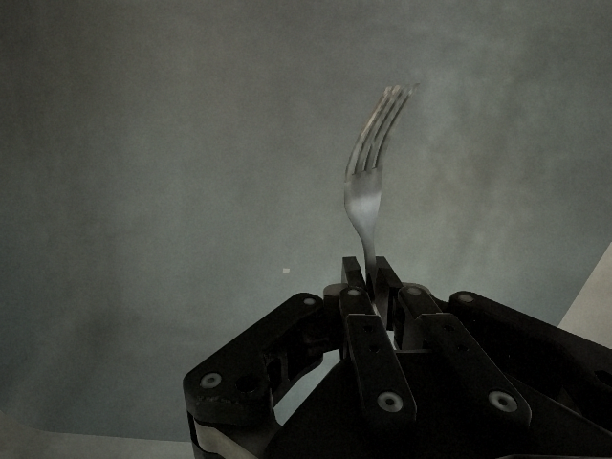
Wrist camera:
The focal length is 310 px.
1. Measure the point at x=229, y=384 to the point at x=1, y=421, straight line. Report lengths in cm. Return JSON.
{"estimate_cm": 19.7}
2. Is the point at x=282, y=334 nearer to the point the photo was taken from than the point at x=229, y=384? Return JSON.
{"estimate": false}
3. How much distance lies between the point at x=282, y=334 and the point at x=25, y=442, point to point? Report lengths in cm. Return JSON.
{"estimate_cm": 19.7}
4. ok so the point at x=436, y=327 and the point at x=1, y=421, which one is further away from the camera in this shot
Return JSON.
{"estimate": "point at x=1, y=421"}
